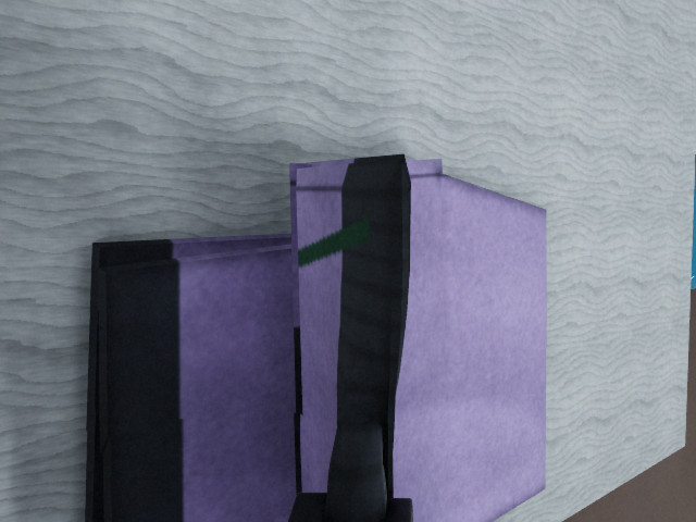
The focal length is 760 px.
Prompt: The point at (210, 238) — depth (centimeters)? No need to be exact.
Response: Close to 23 centimeters.

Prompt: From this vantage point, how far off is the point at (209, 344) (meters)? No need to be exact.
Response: It's about 0.23 meters away.

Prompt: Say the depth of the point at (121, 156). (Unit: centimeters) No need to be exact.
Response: 22 centimeters or so.

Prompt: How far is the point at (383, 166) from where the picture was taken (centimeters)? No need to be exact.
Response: Somewhere near 16 centimeters.

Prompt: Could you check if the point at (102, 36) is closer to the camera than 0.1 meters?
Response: No.

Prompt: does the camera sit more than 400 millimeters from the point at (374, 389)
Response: No.

